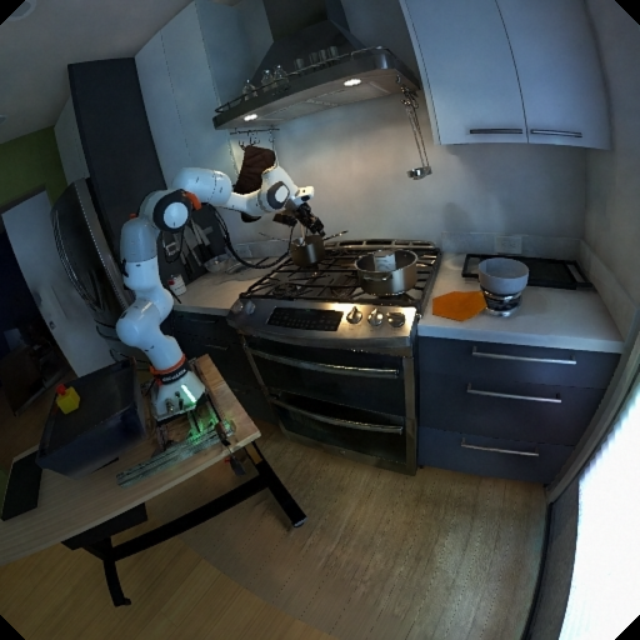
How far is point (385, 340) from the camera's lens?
856mm

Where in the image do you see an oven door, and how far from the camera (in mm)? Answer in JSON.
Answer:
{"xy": [374, 393], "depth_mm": 1063}

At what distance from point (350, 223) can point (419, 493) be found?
4.570ft

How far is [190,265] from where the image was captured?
5.735 ft

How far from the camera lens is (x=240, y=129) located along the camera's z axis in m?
1.204

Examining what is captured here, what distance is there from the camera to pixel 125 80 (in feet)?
3.560

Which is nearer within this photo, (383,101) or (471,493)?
(383,101)

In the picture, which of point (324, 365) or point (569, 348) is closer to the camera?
point (569, 348)

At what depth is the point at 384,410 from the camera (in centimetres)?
109.1

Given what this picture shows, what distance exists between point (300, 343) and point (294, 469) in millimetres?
900

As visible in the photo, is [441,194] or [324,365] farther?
[441,194]

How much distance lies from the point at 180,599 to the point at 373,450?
1231 mm

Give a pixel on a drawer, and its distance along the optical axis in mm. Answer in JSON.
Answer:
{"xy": [500, 405], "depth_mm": 887}

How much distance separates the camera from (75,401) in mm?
790

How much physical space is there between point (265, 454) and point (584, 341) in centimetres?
164.4

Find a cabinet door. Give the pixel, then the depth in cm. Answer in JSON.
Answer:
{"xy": [474, 83], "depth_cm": 63.8}

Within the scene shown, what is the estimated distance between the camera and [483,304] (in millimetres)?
836

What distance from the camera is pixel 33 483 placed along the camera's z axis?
2.114ft

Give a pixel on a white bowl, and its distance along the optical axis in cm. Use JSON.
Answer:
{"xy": [516, 275], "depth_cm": 86.1}

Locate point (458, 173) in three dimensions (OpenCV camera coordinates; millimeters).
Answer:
(596, -634, 1091)

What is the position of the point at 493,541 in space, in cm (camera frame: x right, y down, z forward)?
(74.5, 95.5, 88.5)
